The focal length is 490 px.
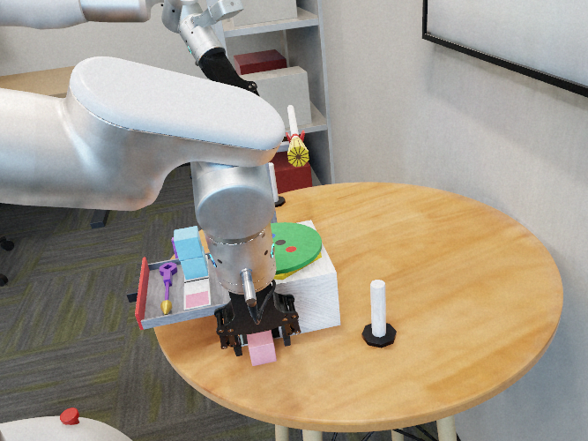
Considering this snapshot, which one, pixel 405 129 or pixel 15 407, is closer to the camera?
pixel 405 129

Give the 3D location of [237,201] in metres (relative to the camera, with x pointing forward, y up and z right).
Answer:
(0.351, 0.013, -0.040)

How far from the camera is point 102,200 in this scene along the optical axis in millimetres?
316

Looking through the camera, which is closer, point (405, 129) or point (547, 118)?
point (547, 118)

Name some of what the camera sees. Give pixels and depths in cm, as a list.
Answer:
- plank (197, 287): 62.1 cm
- post (375, 336): 59.0 cm
- broom (299, 148): 67.1 cm
- blue building block (189, 236): 61.8 cm

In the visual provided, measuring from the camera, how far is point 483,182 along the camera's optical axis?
3.017ft

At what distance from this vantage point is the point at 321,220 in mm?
879

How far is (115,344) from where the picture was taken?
183.9 cm

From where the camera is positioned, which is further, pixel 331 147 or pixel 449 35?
pixel 331 147

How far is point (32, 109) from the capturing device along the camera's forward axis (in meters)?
0.29

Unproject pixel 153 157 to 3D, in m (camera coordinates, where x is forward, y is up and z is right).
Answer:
(0.307, 0.038, -0.086)

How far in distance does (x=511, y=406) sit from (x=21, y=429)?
961mm

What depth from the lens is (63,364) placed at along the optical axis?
5.816 ft

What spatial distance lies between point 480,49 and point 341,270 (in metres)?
0.42

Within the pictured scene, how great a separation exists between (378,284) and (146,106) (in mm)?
352

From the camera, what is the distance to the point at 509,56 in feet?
2.39

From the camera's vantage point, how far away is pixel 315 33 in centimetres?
214.0

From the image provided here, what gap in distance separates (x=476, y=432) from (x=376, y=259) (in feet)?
2.20
